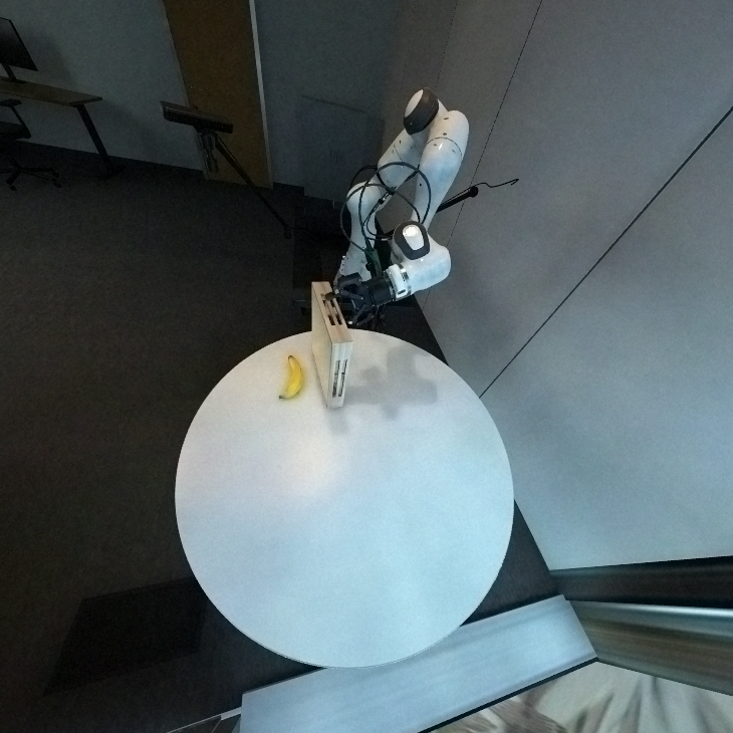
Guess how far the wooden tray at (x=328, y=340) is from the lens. approx. 645 millimetres
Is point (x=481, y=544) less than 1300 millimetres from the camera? yep
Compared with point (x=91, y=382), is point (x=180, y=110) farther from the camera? nope
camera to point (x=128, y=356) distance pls approx. 1718 millimetres
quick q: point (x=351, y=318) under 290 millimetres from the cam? nope
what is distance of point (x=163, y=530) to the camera approx. 1134 millimetres
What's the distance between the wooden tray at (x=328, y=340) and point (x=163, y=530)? approx. 1265 millimetres
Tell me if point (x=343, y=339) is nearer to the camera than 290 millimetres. nope
